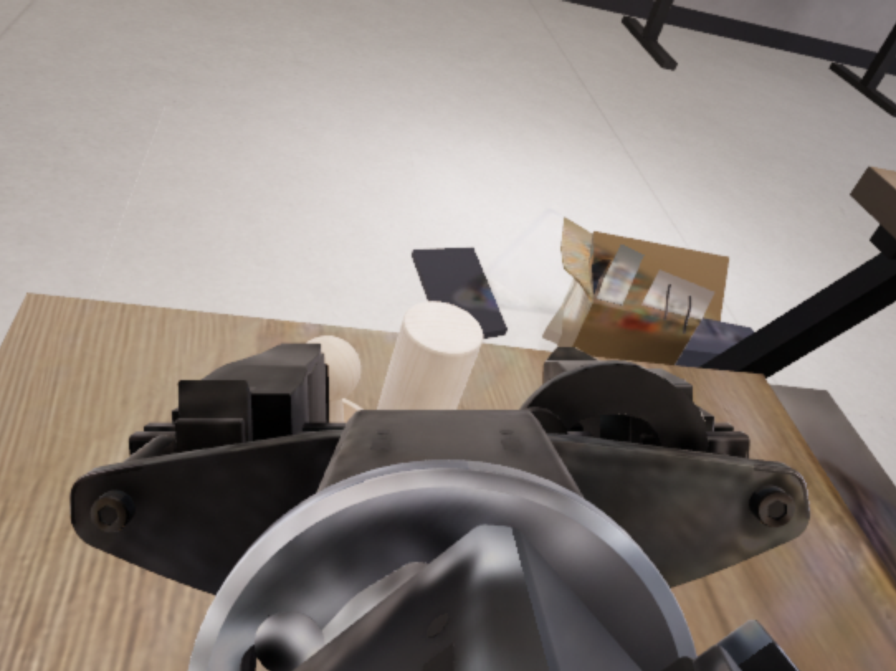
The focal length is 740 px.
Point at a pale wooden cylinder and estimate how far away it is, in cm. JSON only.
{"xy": [437, 336], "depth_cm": 25.3}
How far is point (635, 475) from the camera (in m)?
0.10
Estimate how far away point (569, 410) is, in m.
0.11
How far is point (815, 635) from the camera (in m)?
0.31
